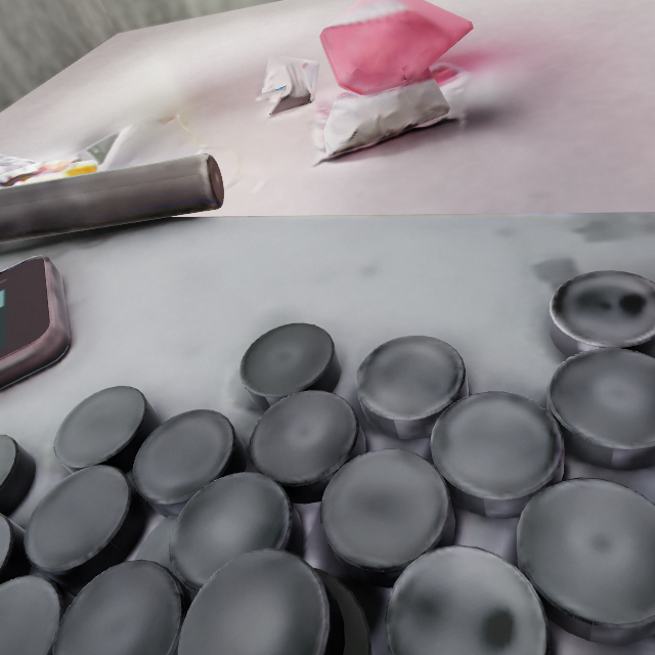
* **camera-to-grey disc located at (479,437) distance:** 150 mm
* **the mallet located at (104,190) camera depth:** 292 mm
* **the spot at (404,212)-the spot at (556,610) closer to camera:** the spot at (556,610)
* **the spot at (172,415) depth estimate:** 201 mm
